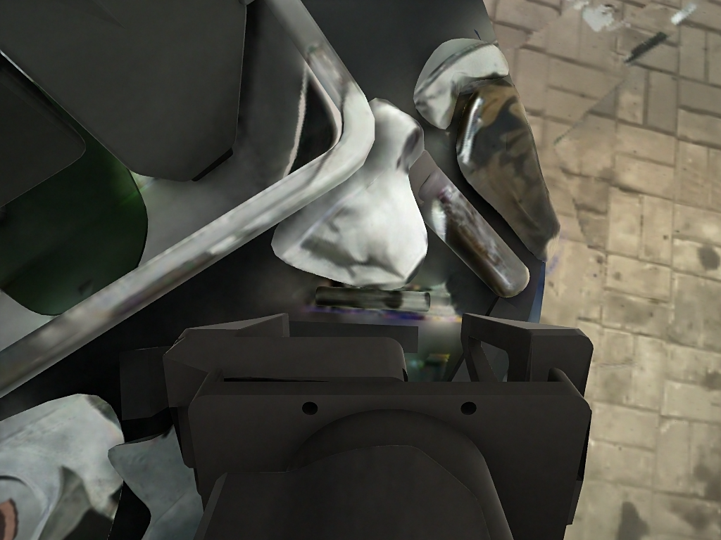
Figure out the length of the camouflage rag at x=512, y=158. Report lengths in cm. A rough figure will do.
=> That's around 12 centimeters.
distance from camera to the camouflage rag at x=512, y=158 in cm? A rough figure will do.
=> 30 centimeters.
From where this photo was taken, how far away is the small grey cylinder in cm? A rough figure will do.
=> That's 25 centimeters.
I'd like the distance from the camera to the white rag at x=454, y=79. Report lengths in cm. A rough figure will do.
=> The depth is 29 centimeters.
